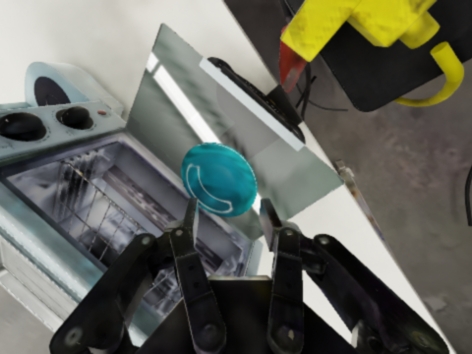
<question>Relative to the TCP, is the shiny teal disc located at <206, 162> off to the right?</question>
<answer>no</answer>
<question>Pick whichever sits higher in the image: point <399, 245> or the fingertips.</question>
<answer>the fingertips</answer>
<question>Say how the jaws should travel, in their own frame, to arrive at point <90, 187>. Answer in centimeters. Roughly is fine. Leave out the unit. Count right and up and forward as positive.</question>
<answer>(-21, -6, +13)</answer>
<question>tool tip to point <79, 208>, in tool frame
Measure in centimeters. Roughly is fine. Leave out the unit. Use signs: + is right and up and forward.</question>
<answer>(-24, -10, +13)</answer>
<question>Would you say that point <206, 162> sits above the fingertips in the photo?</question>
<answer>yes</answer>
